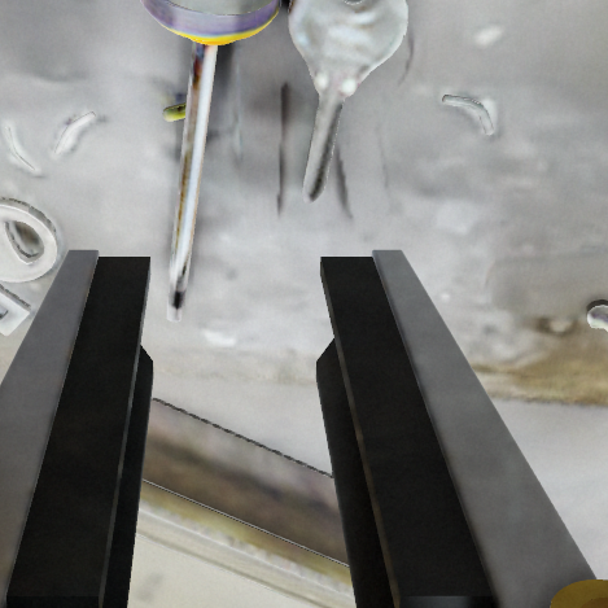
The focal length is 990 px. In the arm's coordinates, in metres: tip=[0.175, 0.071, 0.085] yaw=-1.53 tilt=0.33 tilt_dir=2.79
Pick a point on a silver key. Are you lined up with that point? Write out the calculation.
Silver key: at (340, 61)
Spot straight below the gripper: (271, 94)
Error right in the picture ≈ 0.012 m
Error up in the picture ≈ 0.011 m
Picture right, in the arm's axes = (cos(yaw), sin(yaw)) = (cos(-1.53), sin(-1.53)) = (0.041, -0.999)
Picture up, in the arm's axes = (-sin(yaw), cos(yaw)) = (0.999, 0.041)
Move = error right × picture right + error up × picture up = 0.012 × (0.041, -0.999) + 0.011 × (0.999, 0.041) = (0.011, -0.012) m
Goal = tip + move = (0.175, 0.071) + (0.011, -0.012) = (0.186, 0.059) m
Distance to move = √(0.011² + (-0.012)²) = 0.016 m
Lined up (within 0.02 m)? 0.016 < 0.02, so yes
